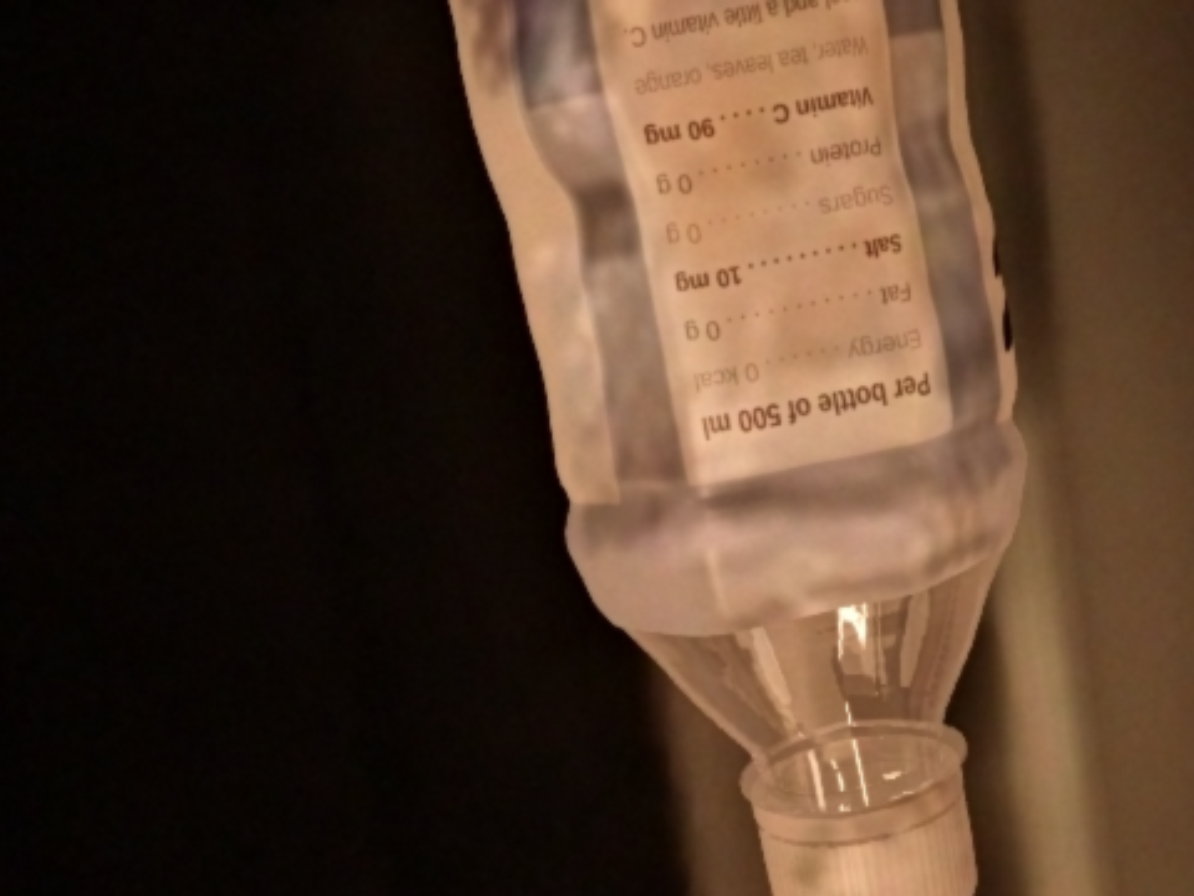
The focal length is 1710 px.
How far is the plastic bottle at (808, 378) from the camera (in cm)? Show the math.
Physical size ≈ 5.9 cm
Edge pixels: (550, 422), (1012, 345)
Apparent size = sqrt((1012 - 550)^2 + (422 - 345)^2) = 468 px
Distance from the camera = focal length * physical size / apparent size = 1710 * 5.9 / 468 = 21.6 cm
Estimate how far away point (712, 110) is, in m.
0.198
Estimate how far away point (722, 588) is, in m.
0.208
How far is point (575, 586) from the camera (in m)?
0.276
